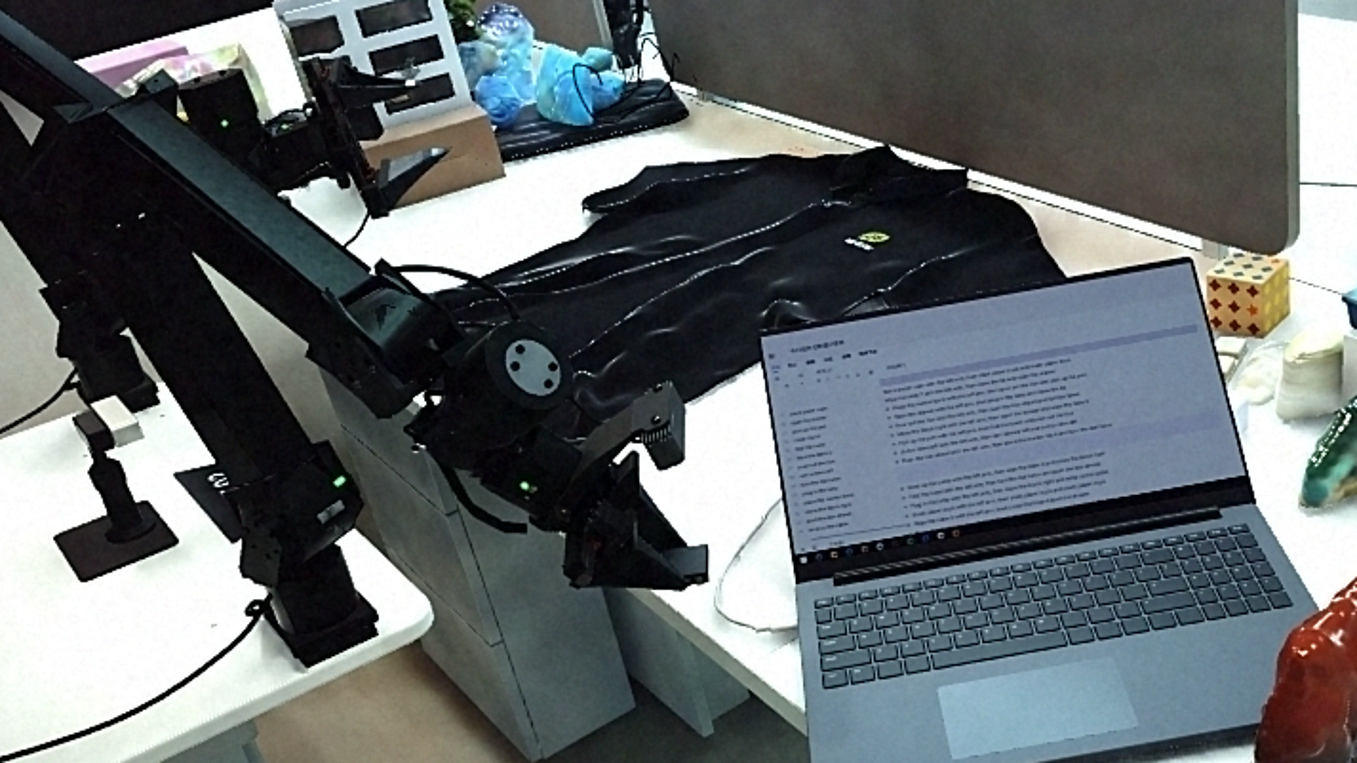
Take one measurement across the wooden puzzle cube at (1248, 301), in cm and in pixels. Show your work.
Real size: about 8.0 cm
Edge pixels: (1248, 253), (1248, 336)
Size in the image = 336 - 253 = 83 px
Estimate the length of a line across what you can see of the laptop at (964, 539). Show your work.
Real size: about 34.9 cm
Edge pixels: (793, 569), (1254, 489)
Size in the image = sqrt((1254 - 793)^2 + (569 - 489)^2) = 468 px
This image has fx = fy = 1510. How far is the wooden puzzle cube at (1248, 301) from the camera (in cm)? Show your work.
Distance from the camera = focal length * real size / size in the image = 1510 * 8.0 / 83 = 145.5 cm
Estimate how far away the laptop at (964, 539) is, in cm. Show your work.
Distance from the camera = focal length * real size / size in the image = 1510 * 34.9 / 468 = 112.6 cm
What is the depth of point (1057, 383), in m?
1.17
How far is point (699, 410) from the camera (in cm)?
141.4
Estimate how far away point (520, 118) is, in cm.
225.3
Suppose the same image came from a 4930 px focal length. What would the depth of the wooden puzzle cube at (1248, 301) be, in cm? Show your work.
Distance from the camera = focal length * real size / size in the image = 4930 * 8.0 / 83 = 475.2 cm
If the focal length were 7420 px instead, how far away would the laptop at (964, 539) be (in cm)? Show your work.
Distance from the camera = focal length * real size / size in the image = 7420 * 34.9 / 468 = 553.3 cm
